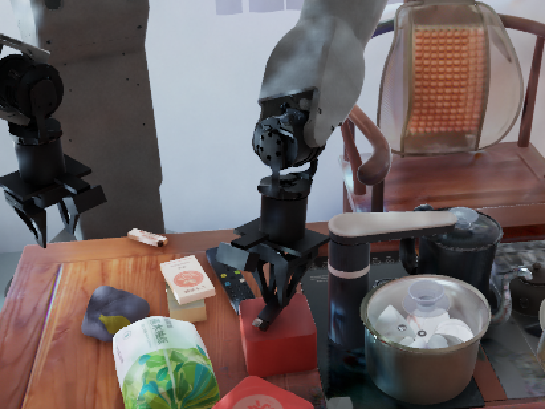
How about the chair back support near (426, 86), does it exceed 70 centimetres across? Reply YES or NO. NO
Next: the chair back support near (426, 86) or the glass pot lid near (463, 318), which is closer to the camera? the glass pot lid
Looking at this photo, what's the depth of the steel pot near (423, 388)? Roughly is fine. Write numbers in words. ninety-two centimetres
